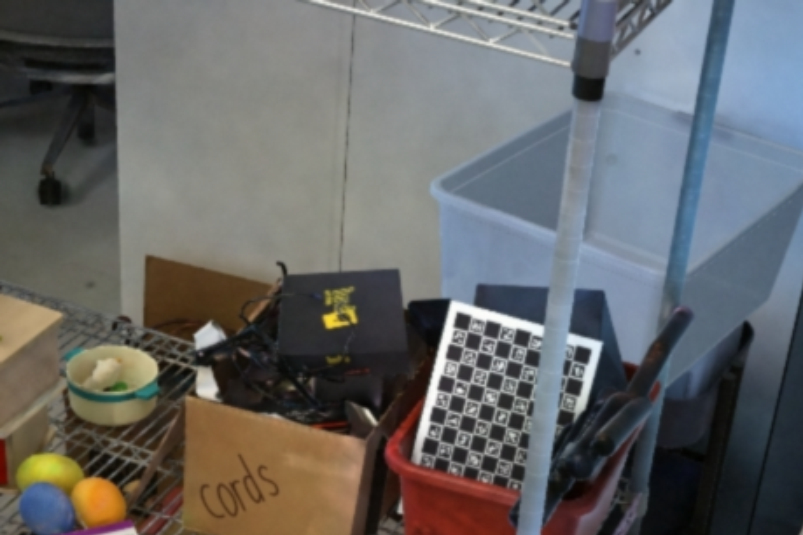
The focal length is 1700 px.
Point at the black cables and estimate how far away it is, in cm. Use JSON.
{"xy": [207, 359], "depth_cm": 210.8}
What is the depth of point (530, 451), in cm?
177.1
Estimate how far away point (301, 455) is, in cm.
207.6
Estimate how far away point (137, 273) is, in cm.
335.5
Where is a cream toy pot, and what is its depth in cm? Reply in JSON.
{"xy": [118, 408], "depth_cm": 233.6}
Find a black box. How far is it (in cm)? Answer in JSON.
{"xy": [385, 333], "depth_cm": 212.0}
